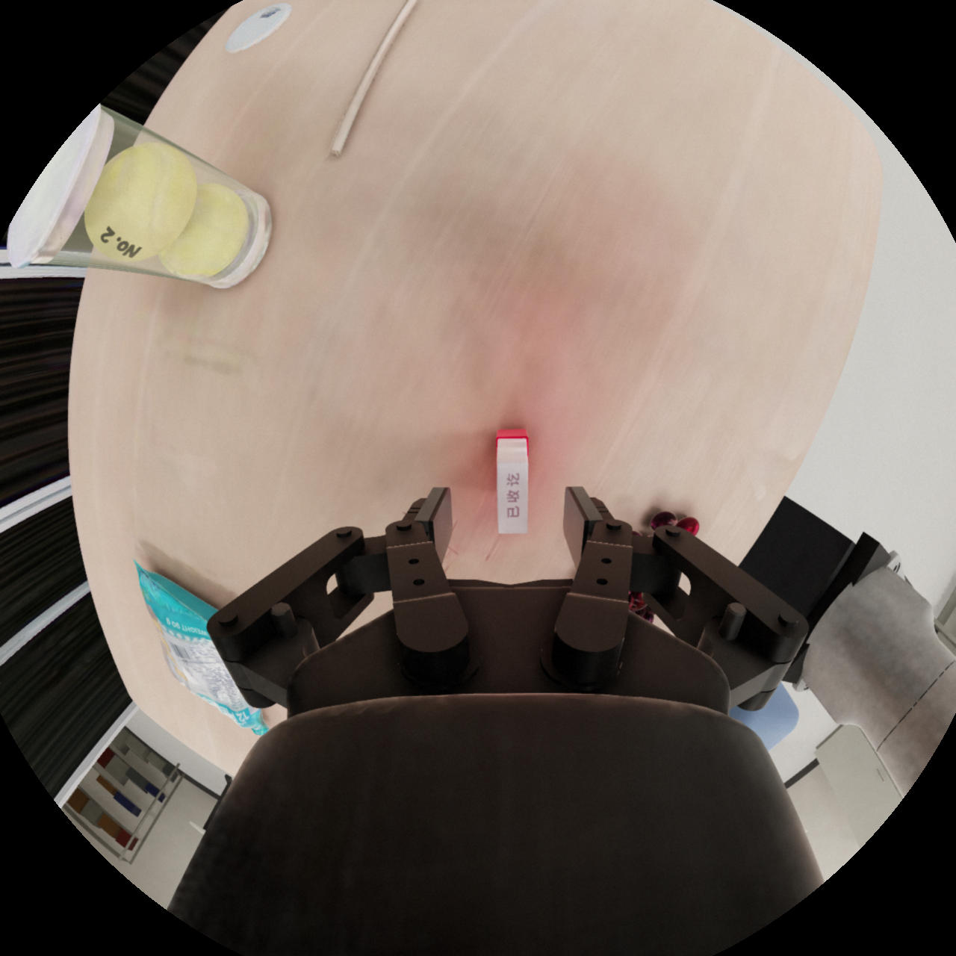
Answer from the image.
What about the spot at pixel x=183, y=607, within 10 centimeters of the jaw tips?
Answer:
No
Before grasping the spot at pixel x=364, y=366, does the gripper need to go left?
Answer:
Yes
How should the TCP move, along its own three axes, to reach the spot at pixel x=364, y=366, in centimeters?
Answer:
8.7 centimeters to the left, 6.0 centimeters up, 7.4 centimeters forward
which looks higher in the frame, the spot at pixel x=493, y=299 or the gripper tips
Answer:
The spot at pixel x=493, y=299
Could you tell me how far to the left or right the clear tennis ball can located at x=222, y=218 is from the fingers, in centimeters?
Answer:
15.3 centimeters to the left
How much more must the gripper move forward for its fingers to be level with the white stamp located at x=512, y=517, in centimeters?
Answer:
0.8 centimeters
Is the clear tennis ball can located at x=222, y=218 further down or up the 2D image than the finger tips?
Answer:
Up
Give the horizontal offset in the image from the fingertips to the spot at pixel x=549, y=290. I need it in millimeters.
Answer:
23 millimeters to the right
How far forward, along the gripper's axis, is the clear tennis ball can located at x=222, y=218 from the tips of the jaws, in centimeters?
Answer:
1.7 centimeters
